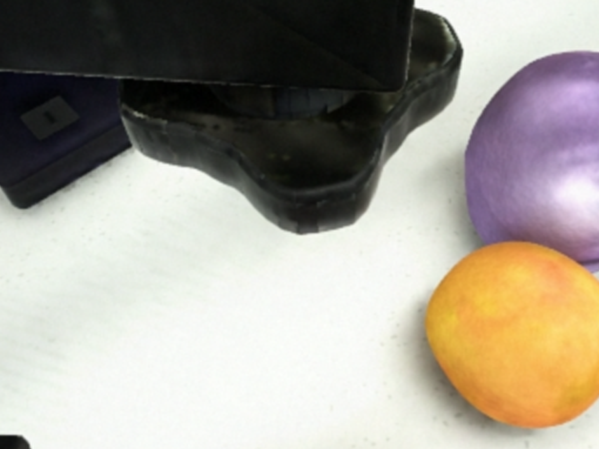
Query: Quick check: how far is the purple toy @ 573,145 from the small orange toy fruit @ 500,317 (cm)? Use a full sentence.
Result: The estimated distance from the small orange toy fruit @ 500,317 to the purple toy @ 573,145 is 5.3 cm.
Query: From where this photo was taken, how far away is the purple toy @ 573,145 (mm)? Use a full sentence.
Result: The purple toy @ 573,145 sits 178 mm from the camera.
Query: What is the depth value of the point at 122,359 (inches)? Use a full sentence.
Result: The camera sees the point at 122,359 at a depth of 8.4 in.
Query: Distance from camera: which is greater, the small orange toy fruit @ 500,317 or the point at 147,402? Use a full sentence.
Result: Of the small orange toy fruit @ 500,317 and the point at 147,402, the more distant from the viewpoint is the point at 147,402.
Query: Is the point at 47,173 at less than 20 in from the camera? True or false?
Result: true
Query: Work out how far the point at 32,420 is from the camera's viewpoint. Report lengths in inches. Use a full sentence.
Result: Measured from the camera, the point at 32,420 is 8.0 in away.
